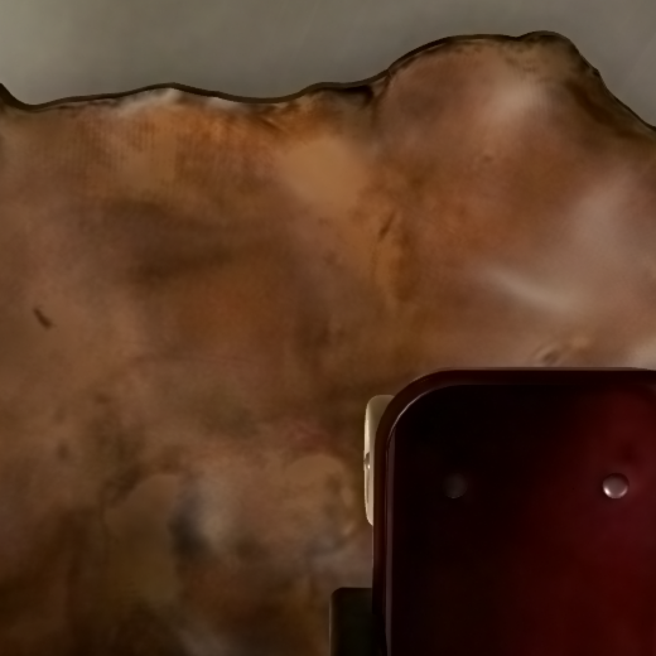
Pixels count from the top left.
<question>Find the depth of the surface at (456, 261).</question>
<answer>22.9 cm.</answer>
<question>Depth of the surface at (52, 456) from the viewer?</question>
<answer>23.3 cm.</answer>
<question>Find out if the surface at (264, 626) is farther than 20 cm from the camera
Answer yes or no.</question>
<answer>Yes.</answer>
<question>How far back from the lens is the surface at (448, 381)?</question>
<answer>14.1 cm.</answer>
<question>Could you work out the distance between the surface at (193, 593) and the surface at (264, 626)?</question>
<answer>1.9 cm.</answer>
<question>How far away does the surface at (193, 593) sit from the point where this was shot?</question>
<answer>25.7 cm.</answer>
